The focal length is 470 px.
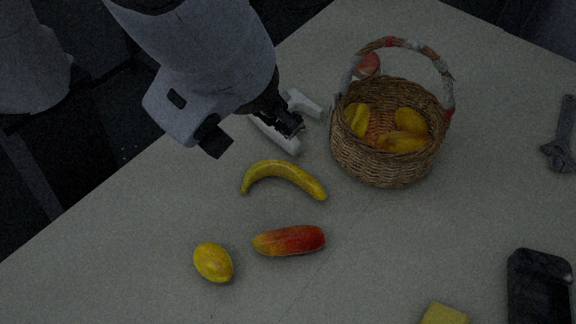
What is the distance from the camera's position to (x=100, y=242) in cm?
76.7

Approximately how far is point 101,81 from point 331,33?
1214 mm

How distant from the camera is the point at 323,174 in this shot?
88.2 centimetres

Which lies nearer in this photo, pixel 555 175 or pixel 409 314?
pixel 409 314

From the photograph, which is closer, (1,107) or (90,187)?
(1,107)

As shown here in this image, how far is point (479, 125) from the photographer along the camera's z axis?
38.89 inches

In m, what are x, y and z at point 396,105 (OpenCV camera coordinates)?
(0.223, -0.116, 0.964)

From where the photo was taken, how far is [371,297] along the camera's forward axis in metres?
0.742

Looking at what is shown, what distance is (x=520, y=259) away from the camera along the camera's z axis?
0.761 metres

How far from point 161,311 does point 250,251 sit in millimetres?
166

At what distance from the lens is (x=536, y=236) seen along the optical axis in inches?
32.75

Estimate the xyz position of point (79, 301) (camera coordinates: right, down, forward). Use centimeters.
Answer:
(-31.3, 21.1, 70.6)

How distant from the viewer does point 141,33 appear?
29.9 cm

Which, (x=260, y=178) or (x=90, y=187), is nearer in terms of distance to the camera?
(x=260, y=178)

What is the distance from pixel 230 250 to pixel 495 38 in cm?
86.3

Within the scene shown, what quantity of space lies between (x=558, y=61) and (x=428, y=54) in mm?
613

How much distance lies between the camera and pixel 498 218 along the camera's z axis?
84.9 centimetres
